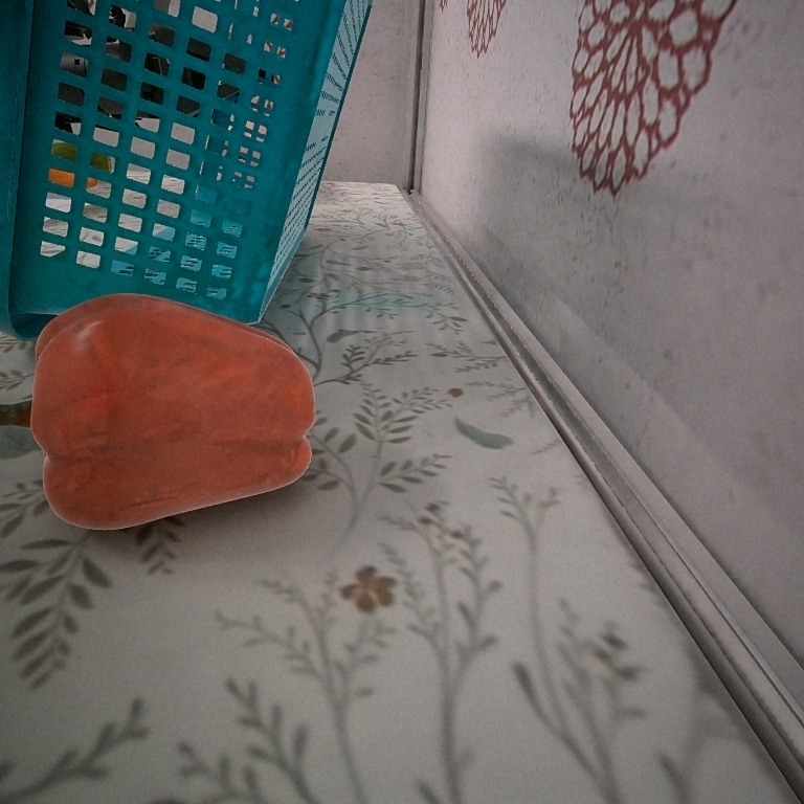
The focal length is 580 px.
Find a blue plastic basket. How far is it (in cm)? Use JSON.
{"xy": [303, 144], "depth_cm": 25.4}
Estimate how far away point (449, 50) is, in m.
0.763
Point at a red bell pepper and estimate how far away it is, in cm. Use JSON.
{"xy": [139, 441], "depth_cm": 14.0}
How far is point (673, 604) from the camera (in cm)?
17.0
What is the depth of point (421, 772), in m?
0.109
